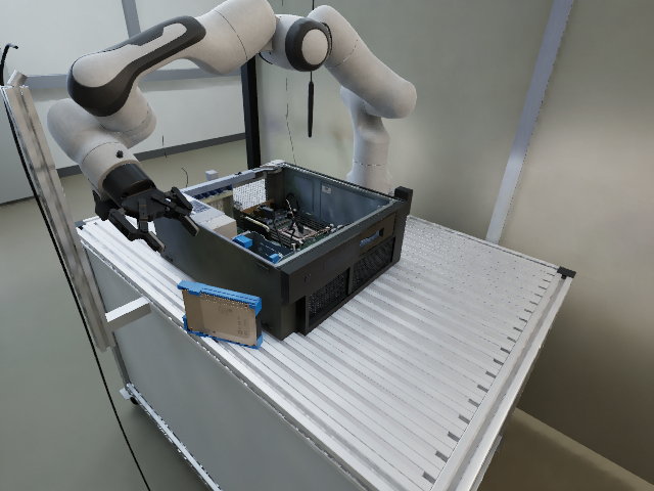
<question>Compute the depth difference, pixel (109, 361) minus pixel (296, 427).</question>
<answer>43.2 inches</answer>
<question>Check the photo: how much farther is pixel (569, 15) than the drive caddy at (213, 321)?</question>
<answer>10.4 inches</answer>
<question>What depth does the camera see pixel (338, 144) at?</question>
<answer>63.2 inches</answer>
